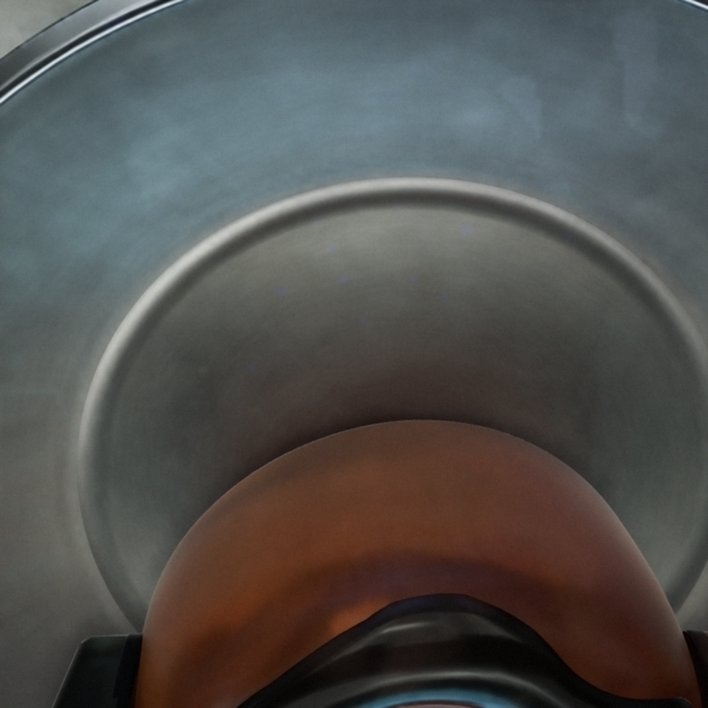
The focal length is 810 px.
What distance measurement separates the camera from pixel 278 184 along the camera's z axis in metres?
0.094

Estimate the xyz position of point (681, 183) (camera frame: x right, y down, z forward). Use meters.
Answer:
(0.035, -0.018, 0.086)

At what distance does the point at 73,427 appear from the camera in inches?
4.18

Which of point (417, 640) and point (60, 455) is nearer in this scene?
point (417, 640)

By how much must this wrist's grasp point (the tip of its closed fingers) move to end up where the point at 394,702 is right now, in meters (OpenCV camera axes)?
(-0.003, -0.008, -0.028)

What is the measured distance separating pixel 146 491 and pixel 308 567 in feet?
0.148

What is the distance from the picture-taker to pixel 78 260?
91mm

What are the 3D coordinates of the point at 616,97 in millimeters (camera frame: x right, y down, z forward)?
(25, -25, 79)

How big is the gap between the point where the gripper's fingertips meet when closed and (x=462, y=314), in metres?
0.044

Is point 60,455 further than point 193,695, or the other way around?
point 60,455

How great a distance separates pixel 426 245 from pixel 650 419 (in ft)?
0.127

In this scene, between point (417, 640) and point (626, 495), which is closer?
point (417, 640)

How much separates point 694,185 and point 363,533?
5.1cm

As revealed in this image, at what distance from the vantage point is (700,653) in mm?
86

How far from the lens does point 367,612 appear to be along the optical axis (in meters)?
0.070

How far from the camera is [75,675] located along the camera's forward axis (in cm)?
8.3

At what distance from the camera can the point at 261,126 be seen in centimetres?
8.4

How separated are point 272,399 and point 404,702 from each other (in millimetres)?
45

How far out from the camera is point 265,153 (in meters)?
0.088

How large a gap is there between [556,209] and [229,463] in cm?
5.4

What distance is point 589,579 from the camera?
0.241 feet

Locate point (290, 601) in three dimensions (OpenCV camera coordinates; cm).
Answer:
(-0.6, 2.2, 7.2)

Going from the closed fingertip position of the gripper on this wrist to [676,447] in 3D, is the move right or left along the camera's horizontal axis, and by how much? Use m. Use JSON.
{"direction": "right", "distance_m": 0.037}

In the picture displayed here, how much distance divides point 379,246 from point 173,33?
3.7cm
